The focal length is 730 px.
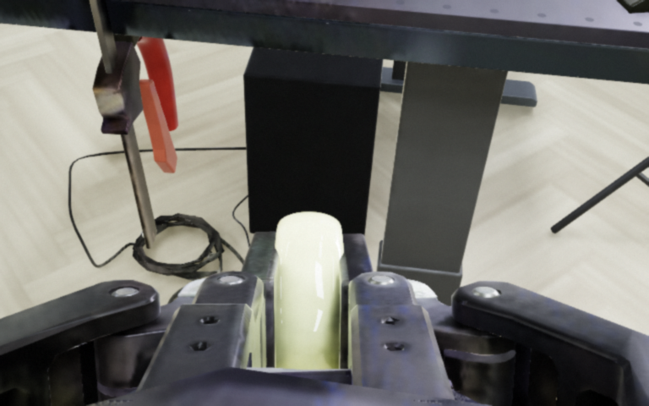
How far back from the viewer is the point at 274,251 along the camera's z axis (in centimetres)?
16.1

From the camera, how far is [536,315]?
0.393 ft

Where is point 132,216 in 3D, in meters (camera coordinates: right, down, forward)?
(-0.375, 0.027, 1.428)

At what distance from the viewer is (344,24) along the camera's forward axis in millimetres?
472

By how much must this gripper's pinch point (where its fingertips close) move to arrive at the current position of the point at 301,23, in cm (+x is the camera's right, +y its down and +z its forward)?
(-1.2, -13.4, 29.2)

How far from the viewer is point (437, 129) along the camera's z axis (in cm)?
59.7

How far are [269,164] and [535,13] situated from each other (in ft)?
2.777

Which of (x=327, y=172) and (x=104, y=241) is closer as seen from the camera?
(x=327, y=172)

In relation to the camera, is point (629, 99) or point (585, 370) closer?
point (585, 370)

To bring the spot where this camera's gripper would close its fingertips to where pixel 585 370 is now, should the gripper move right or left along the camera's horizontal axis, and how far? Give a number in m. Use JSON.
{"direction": "right", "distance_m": 0.043}

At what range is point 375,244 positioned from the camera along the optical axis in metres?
1.400

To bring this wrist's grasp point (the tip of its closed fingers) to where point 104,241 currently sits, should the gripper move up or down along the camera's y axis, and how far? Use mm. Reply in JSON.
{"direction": "down", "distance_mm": 55}

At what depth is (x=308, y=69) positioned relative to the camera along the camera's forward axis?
1.181m

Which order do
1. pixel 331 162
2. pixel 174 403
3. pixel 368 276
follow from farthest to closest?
pixel 331 162 → pixel 368 276 → pixel 174 403

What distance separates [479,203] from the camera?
150.5 cm

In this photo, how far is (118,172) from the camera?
5.010 ft

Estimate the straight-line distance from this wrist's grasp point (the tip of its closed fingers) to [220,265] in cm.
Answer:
116.7

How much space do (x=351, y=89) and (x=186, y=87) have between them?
738 mm

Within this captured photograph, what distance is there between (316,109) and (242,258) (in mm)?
328

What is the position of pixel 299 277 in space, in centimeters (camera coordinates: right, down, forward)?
(-0.5, 1.6, 15.4)

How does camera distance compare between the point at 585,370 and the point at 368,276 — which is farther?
the point at 368,276

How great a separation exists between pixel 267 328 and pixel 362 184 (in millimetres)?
1145

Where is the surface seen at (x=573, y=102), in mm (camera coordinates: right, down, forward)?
(615, -248, 1809)

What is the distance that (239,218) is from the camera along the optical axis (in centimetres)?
143.8

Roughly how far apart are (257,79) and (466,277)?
1.733 ft

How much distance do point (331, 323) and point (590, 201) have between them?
1.324 metres

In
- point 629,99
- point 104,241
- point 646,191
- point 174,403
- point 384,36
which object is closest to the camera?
point 174,403
